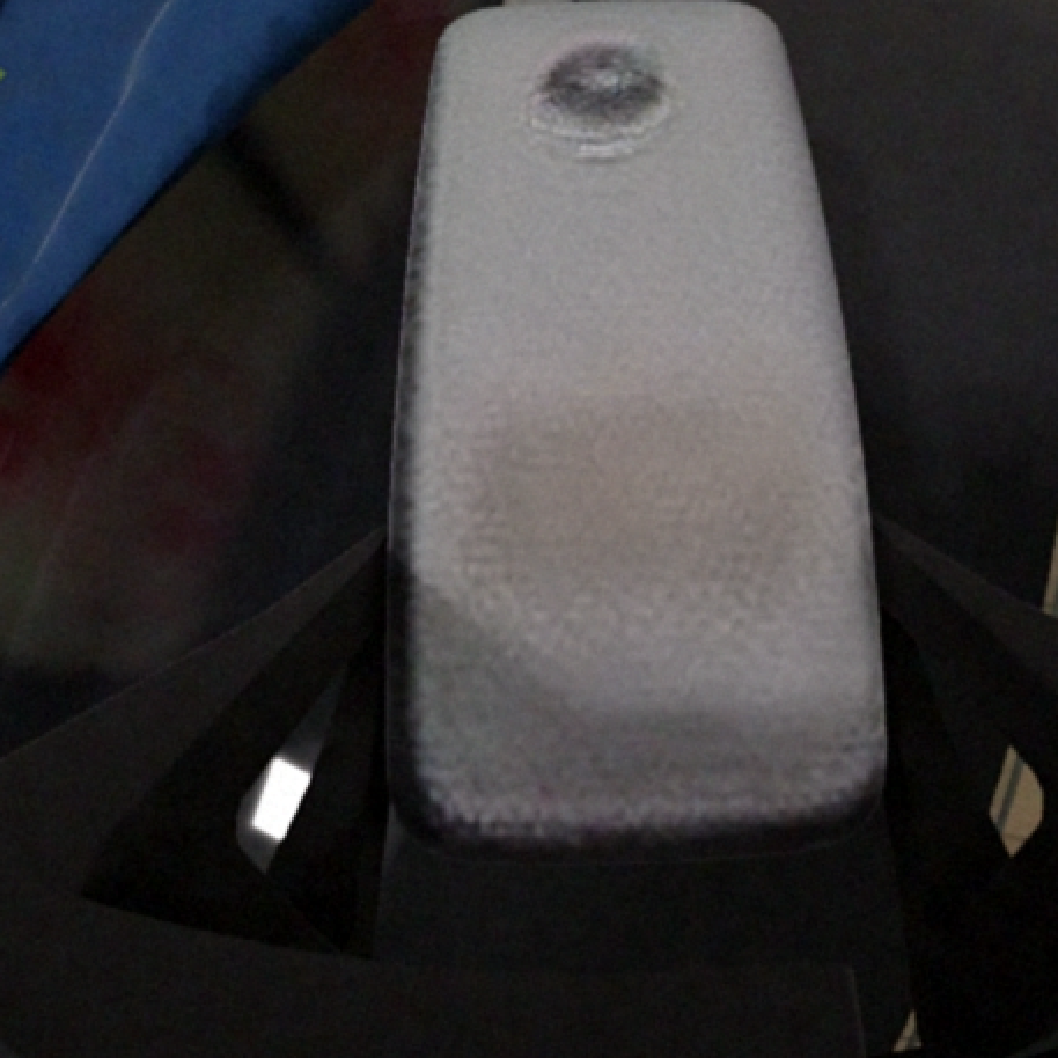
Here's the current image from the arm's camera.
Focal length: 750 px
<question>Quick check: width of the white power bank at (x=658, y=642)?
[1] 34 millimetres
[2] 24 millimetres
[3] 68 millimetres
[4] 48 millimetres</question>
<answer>[3] 68 millimetres</answer>
